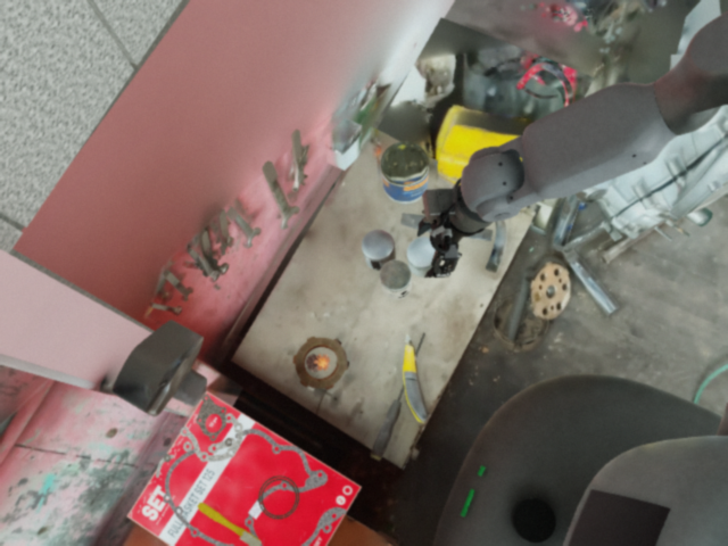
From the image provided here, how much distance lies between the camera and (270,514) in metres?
1.12

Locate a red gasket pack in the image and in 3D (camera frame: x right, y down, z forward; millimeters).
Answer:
[231, 478], at (-214, 331, 1146)

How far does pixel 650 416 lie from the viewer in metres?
1.07

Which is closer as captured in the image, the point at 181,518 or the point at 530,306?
the point at 181,518

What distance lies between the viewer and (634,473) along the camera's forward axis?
62.1 cm

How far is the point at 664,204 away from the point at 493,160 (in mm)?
347

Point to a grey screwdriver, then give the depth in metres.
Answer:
(377, 453), 1.202 metres

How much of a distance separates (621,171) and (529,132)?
0.13 m

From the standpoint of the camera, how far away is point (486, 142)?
133.6cm

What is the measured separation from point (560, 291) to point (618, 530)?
33.13 inches

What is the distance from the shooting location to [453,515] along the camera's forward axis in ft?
3.58

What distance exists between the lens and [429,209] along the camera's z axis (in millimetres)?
1033

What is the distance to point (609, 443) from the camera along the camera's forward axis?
106.2cm

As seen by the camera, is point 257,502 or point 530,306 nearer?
point 257,502

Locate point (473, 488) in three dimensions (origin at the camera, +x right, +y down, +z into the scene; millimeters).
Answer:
(167, 328, 1083)

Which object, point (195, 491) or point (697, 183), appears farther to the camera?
point (195, 491)

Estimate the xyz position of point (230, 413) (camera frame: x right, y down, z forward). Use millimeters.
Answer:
(-221, 232, 1174)

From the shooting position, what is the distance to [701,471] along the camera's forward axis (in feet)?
1.78

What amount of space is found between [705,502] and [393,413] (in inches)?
28.77

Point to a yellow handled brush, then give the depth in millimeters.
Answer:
(209, 511), 1126 millimeters

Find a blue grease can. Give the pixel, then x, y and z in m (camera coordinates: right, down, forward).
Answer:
[398, 174], at (0.063, -0.180, 1.297)

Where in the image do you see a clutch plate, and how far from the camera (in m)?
(548, 298), 1.381 m
